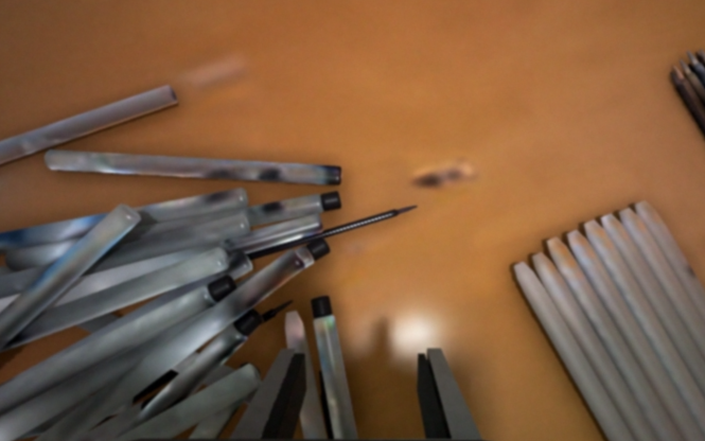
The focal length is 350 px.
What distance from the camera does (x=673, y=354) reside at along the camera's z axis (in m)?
0.146

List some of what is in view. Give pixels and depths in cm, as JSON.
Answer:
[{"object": "pale grey pen barrel", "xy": [582, 371], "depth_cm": 14.5}, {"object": "thin dark stick", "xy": [695, 100], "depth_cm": 18.5}, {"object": "grey tube", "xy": [179, 240], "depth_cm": 15.3}]

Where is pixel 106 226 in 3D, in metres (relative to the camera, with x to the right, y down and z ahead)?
(-0.093, 0.002, 0.140)

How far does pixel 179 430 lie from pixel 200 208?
0.292 feet

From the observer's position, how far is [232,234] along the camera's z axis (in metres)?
0.156

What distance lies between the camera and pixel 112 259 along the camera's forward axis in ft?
0.495

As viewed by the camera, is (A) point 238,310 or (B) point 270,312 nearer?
(A) point 238,310

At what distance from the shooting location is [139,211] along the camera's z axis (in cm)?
16.5

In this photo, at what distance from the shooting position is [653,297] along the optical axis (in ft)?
0.502

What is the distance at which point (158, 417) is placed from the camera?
0.126m

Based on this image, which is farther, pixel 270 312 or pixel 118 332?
pixel 270 312

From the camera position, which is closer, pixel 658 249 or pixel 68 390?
pixel 68 390

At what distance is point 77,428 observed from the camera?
0.132 metres

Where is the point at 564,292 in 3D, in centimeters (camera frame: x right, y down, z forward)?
(9.6, 3.2, 15.3)

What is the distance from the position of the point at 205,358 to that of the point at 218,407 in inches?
0.77

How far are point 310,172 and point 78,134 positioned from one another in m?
0.114

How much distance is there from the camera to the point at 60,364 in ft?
0.430

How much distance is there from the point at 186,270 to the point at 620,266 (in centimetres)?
18.9
